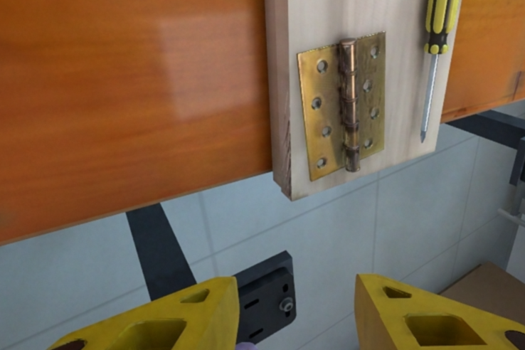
Q1. Shift needed to aim at the wooden board at pixel (269, 12), excluding any forward motion (mm)?
A1. Shift 17mm to the left and 57mm up.

Q2. Robot, how far forward along the gripper's pointing direction is the brass door hinge from your fingertips (mm)?
A2. The brass door hinge: 182mm.

Q3. The wooden board at pixel (269, 12): still ahead of the fingertips after they advance 100mm in the direction they face? Answer yes or no.
A3. Yes

Q4. After a 46mm push forward along its pointing axis, is the end effector still shy of the point at (10, 195)? Answer yes or no.
A4. Yes

Q5. what sideways move puts the gripper in line with the brass door hinge (mm)?
A5. It's 32mm to the right.

Q6. Sideways distance, fingertips to the point at (10, 195) (mm)?
A6. I'd say 167mm to the left.

